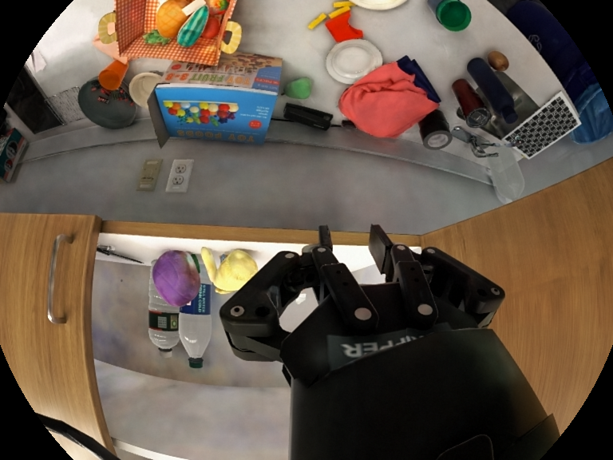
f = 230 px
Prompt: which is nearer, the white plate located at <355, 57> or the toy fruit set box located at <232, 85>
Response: the toy fruit set box

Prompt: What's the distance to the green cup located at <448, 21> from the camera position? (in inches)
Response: ~10.7 inches

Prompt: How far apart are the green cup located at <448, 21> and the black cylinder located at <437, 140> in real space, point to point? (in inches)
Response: ~18.1 inches

